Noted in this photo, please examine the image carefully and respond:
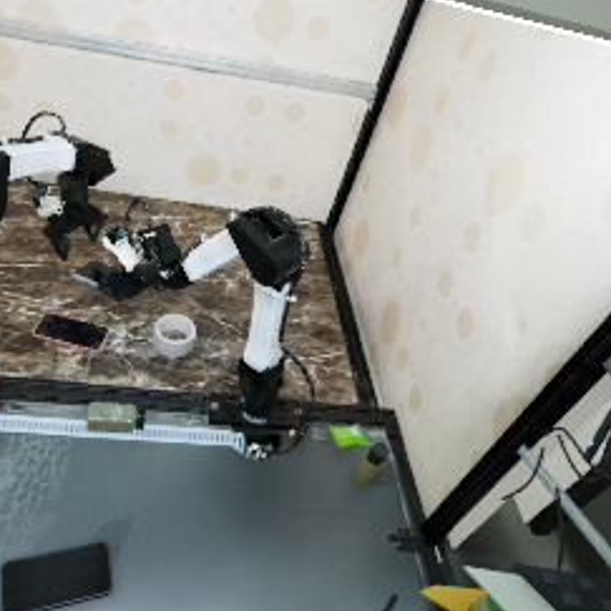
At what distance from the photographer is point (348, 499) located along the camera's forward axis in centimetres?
104.3

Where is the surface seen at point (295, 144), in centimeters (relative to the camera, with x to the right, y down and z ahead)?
(-3.9, -46.8, 158.5)

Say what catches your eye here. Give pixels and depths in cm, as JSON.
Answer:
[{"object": "phone", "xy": [49, 574], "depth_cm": 78.9}]

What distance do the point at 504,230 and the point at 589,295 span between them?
22.1 centimetres

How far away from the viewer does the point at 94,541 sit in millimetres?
851

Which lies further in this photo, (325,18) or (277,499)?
(325,18)

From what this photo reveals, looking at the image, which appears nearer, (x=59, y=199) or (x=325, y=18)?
(x=59, y=199)

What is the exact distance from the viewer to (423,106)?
1.27 meters

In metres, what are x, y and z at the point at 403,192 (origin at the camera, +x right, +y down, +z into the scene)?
(0.224, -0.270, 1.329)

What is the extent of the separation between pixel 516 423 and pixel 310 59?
1.05 meters

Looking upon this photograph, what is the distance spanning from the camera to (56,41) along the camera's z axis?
126.2cm

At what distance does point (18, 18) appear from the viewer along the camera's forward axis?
1248 millimetres

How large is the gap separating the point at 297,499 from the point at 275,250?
47.1cm

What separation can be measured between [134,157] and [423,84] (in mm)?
814

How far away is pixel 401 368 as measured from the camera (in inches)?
48.83

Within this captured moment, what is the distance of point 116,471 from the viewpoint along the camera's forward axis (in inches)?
37.26

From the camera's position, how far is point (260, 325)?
0.96m
